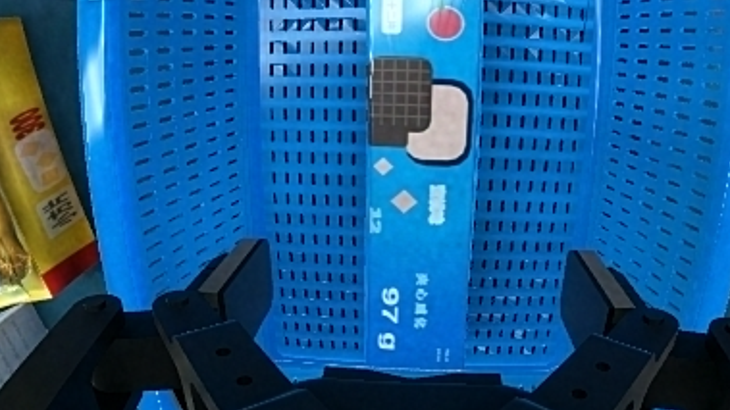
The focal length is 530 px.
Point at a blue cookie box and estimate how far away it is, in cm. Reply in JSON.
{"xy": [418, 330], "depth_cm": 26.3}
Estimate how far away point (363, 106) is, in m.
0.277
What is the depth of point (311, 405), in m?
0.065
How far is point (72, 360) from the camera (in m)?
0.077
